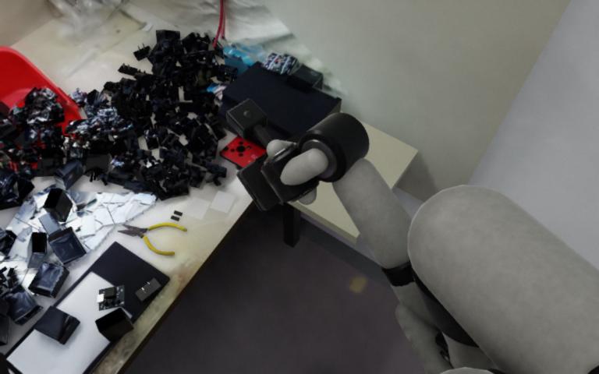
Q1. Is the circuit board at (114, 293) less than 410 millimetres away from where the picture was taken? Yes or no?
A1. no

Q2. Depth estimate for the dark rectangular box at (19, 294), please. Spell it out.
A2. seven hundred eighty-five millimetres

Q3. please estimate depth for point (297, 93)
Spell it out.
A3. nine hundred ninety-eight millimetres

